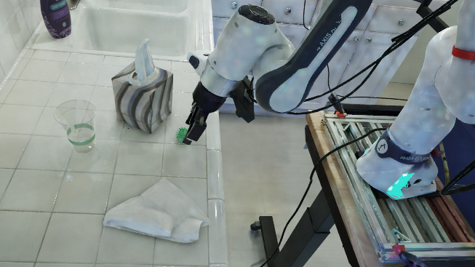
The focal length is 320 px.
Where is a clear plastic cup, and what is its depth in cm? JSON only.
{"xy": [81, 134], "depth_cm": 72.9}
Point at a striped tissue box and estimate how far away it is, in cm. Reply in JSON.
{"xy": [138, 102], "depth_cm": 78.7}
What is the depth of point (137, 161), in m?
0.79
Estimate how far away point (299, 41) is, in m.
1.90
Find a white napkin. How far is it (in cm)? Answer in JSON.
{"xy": [143, 211], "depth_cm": 66.9}
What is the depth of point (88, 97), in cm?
92.0
